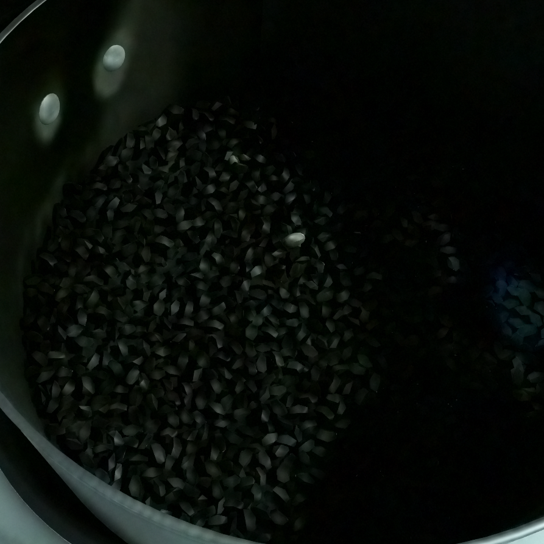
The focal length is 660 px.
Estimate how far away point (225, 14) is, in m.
0.264
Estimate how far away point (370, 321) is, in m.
0.276
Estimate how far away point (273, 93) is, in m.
0.304
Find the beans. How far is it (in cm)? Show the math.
Location: (265, 374)
Edges: (53, 229), (525, 412)
Span in pixels = sqrt((525 - 53)^2 + (412 - 229)^2) = 506 px
Real span ≈ 20.4 cm
Distance = focal length * real span / span in pixels = 660 * 20.4 / 506 = 26.6 cm
